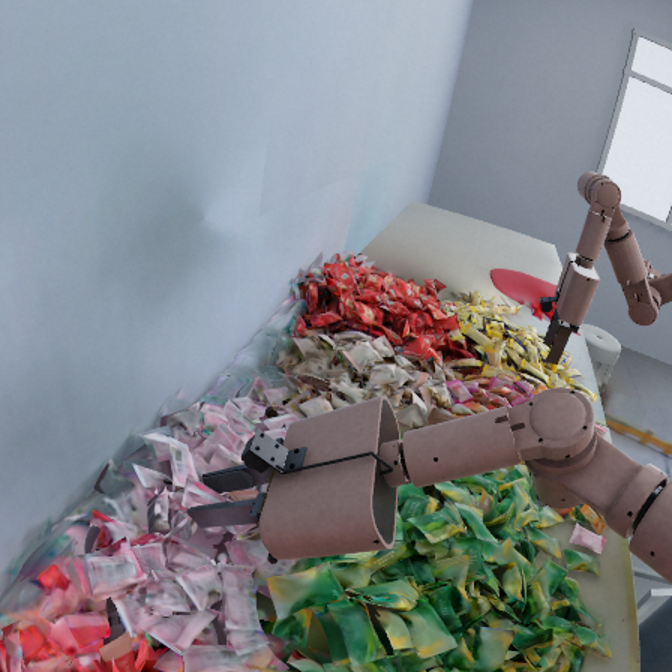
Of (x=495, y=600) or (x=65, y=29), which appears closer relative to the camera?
(x=65, y=29)

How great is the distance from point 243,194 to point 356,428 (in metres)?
0.427

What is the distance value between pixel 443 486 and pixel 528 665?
0.250m

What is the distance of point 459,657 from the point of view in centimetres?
39.1

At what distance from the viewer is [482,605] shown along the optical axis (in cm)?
43.1

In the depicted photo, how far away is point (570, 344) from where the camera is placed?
126.5 cm

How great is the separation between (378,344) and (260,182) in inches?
14.12

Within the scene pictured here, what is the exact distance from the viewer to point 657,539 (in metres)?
0.246

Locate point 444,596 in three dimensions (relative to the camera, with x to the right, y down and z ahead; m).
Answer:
(0.111, 0.262, 0.426)

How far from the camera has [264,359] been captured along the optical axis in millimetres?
853

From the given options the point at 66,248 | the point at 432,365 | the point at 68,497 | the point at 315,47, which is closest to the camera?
the point at 66,248

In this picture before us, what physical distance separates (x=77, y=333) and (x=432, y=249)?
1.499 meters

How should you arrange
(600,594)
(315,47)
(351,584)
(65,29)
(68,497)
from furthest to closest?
(315,47)
(600,594)
(68,497)
(351,584)
(65,29)

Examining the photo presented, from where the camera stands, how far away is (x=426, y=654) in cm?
37.0

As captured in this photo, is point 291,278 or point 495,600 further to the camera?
point 291,278

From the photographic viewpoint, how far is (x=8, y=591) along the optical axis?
0.362 m

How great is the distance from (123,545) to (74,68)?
438 millimetres

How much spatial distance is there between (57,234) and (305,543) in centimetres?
32.7

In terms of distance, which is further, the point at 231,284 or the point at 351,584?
the point at 231,284

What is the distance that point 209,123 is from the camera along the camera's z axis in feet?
1.721

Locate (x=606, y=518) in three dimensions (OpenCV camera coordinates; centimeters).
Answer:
(19.7, 12.9, 29.1)

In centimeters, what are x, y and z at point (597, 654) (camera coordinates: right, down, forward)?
(34.9, 41.5, 46.5)

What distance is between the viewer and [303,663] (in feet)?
1.209
